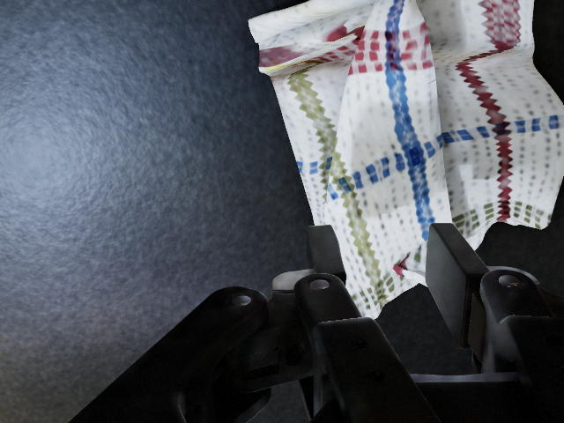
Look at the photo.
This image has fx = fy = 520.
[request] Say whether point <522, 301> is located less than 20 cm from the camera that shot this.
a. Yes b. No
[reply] a.
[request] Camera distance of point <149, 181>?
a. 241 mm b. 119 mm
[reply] a.
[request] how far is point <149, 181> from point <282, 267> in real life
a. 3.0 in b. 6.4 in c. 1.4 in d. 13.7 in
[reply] a.
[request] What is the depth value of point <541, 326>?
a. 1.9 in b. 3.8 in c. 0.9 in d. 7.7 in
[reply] b.
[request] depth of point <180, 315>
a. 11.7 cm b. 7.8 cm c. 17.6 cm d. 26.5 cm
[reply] d.
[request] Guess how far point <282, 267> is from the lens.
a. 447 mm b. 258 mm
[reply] b.
